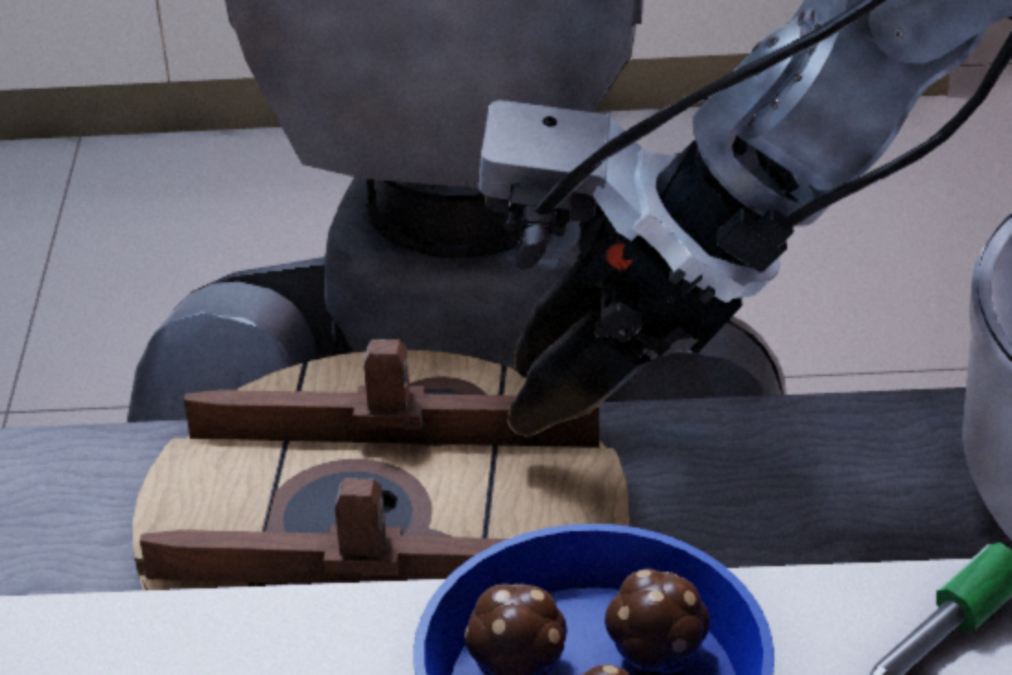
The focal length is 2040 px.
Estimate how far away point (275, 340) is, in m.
1.005
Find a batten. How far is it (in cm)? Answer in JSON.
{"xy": [249, 421], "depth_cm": 85.5}
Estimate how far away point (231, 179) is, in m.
2.410
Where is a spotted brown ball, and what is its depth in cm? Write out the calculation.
Location: (649, 605)
Opposite edges: (630, 662), (684, 579)
Size in pixels = √((684 - 630)² + (662 - 579)²) = 99 px
Real size ≈ 2.9 cm
Distance from the camera = focal length × real size / size in pixels = 2040 × 2.9 / 99 = 59.8 cm
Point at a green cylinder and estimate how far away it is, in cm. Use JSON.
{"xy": [990, 585], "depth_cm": 62.1}
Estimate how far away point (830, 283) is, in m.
2.171
